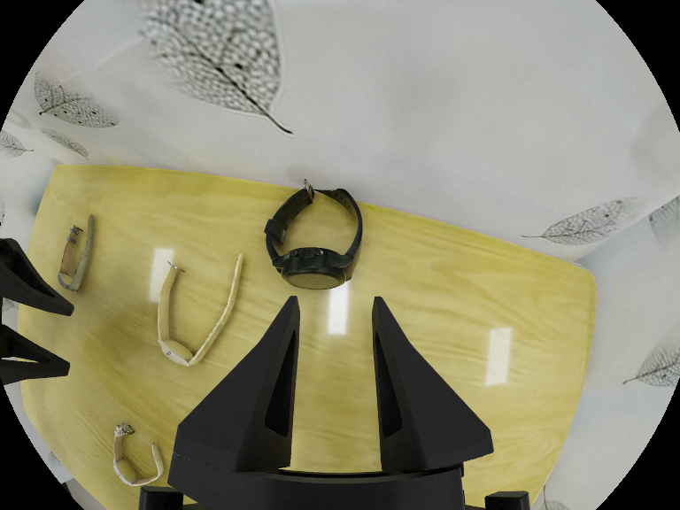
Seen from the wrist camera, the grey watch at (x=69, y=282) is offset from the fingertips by 356 mm to the left.
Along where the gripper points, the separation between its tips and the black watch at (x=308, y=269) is 43 mm.
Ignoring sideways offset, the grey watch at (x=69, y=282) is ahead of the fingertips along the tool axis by 44 mm.
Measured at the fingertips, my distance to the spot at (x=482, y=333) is 165 mm.
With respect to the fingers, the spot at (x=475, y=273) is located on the right.
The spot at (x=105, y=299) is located 293 mm from the end effector's fingertips.
